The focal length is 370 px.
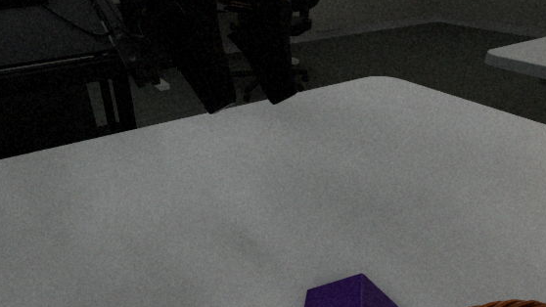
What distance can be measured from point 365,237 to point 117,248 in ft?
0.603

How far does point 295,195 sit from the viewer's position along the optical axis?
0.336 metres

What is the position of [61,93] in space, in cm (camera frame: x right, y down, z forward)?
(-61.2, -17.4, 97.2)

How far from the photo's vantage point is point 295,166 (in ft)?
1.236

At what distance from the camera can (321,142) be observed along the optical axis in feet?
1.391

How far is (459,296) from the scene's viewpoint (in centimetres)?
25.7

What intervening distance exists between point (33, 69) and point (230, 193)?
38.7 centimetres

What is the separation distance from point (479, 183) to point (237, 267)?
0.800 feet

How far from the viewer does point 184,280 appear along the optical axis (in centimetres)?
24.8

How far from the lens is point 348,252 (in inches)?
11.09

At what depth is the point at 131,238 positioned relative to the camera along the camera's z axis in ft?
0.906

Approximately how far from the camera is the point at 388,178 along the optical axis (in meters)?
0.368

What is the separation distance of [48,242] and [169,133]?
18.9cm

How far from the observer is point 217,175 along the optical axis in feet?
1.164

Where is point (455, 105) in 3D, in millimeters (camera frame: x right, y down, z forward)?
(242, -71, 536)

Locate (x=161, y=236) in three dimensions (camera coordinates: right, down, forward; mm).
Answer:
(-87, 61, 281)
